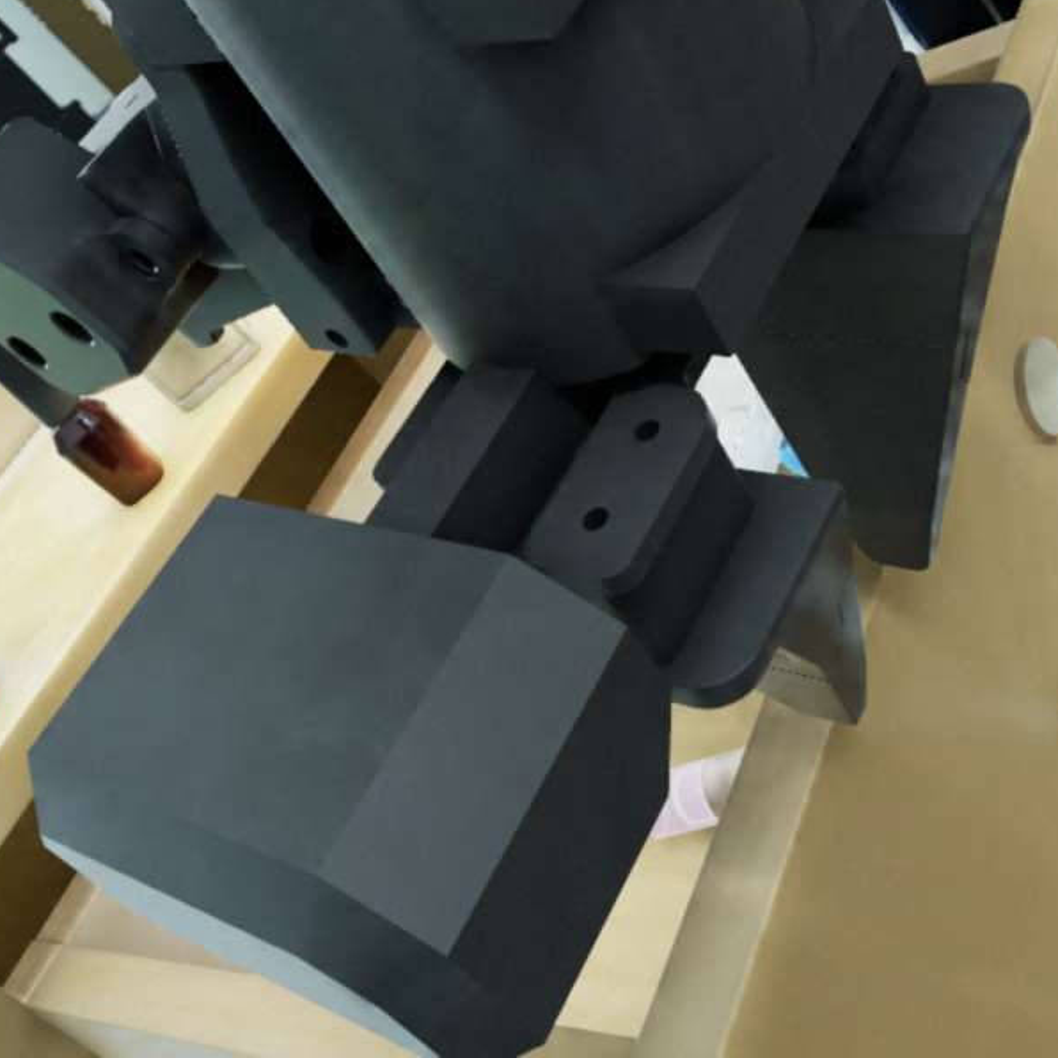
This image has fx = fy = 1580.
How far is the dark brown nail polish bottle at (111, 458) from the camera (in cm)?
46.0
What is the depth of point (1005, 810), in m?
0.290
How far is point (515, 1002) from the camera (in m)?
0.138
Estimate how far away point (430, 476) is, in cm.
16.9
